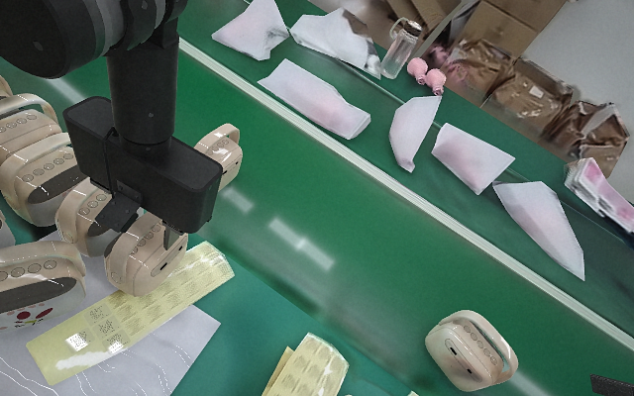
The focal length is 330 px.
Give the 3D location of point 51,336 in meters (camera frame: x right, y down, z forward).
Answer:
(-0.323, 0.168, 0.404)

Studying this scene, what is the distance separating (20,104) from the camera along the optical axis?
45.1cm

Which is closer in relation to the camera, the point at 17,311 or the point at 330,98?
the point at 17,311

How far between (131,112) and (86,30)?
0.367 feet

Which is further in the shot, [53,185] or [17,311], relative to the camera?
[53,185]

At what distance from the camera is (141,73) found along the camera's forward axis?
23.3 centimetres

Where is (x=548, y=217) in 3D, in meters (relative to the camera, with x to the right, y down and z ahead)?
(0.647, 0.054, 0.929)

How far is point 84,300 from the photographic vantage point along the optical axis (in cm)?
44.1

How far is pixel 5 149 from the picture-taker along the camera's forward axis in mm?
450

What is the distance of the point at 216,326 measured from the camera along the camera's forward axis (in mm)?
479

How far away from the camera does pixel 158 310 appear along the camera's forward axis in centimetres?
46.2

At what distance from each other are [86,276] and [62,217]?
0.343 feet

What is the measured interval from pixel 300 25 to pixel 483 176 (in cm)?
76.6

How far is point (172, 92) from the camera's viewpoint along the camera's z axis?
26.3cm

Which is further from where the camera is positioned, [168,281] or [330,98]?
[330,98]

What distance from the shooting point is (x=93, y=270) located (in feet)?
1.532

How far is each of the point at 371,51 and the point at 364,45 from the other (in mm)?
36
